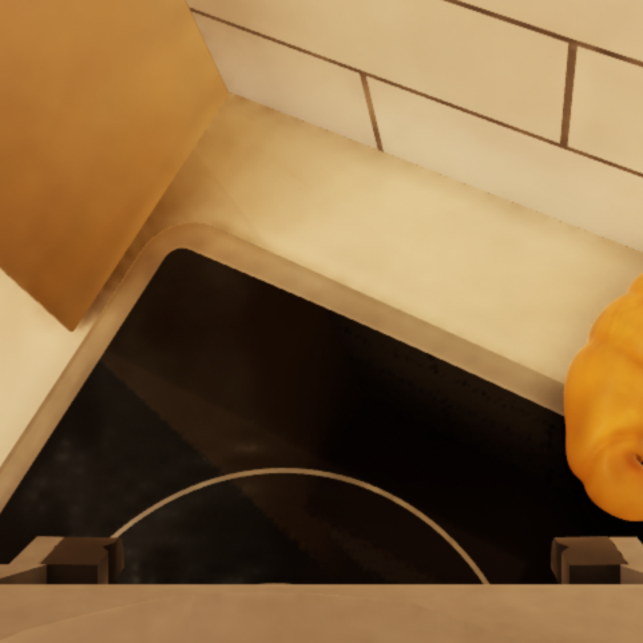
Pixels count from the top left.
Is the spot at pixel [221, 492] on the gripper's line, within 0.4 inches?
=> No.
Find the gripper displacement, left-right and up-down in the camera view, that aligns it with the golden orange croissant. In inches, please. Number only. Positive means left and up.
=> [-2.4, 1.4]
i need the depth for the golden orange croissant
In inches, please. Number only.
=> 8.3
what move, relative to the hand itself, reaches the spot at pixel [451, 476]
In inches, please. Number only. Positive means left and up and forward.
=> [-0.9, 0.3, 1.4]
Depth to the spot at pixel [221, 492], please. In inches, please. Number only.
=> 9.0
